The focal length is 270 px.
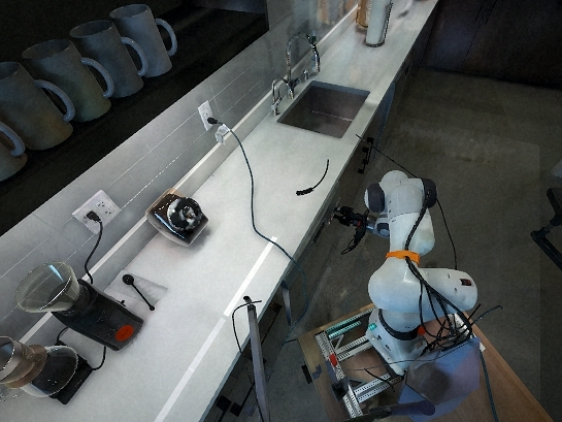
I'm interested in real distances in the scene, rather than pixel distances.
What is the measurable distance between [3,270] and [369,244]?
6.315 feet

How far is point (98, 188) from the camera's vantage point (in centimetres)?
91.2

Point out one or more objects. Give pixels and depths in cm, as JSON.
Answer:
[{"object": "black coffee appliance", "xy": [122, 321], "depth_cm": 85.0}, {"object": "cylinder", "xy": [379, 12], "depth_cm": 195.8}, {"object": "pour-over coffee maker", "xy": [35, 355], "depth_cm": 71.6}, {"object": "mug", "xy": [11, 97], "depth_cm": 42.5}]

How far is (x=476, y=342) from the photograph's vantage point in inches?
27.98

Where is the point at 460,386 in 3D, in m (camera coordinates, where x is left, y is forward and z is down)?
(-0.458, 0.653, 0.448)

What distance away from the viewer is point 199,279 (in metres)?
1.03

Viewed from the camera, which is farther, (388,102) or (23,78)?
(388,102)

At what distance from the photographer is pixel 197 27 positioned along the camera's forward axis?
809mm

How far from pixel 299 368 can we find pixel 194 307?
3.065 feet

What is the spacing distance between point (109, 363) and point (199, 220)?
551 millimetres

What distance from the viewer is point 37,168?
1.511 feet

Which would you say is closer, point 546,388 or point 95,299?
point 95,299

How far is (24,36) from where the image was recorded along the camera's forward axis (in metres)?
0.64

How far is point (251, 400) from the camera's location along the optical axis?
131.8 cm

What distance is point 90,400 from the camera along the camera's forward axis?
2.661 ft

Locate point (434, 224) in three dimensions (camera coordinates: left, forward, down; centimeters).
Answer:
(-121.7, 208.0, 11.0)

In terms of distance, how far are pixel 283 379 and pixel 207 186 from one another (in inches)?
46.44
